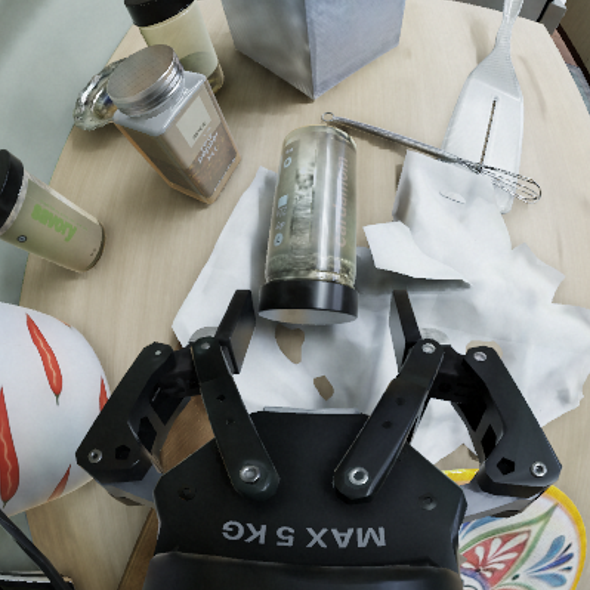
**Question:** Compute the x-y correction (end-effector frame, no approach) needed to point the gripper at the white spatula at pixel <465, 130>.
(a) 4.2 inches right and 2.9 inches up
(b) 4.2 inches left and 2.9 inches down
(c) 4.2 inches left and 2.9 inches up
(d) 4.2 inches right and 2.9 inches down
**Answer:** (a)

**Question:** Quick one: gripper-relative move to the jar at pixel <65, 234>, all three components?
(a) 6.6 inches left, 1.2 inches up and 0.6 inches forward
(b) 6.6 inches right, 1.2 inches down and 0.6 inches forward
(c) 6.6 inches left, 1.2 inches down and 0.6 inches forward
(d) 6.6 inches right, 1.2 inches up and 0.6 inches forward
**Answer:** (a)

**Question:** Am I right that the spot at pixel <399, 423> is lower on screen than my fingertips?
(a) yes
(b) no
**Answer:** (a)

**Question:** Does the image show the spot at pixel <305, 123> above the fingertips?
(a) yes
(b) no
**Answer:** (a)

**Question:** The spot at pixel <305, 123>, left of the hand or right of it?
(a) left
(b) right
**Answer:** (a)

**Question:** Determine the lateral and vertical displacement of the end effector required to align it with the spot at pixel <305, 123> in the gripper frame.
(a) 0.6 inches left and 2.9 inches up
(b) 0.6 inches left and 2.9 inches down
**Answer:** (a)

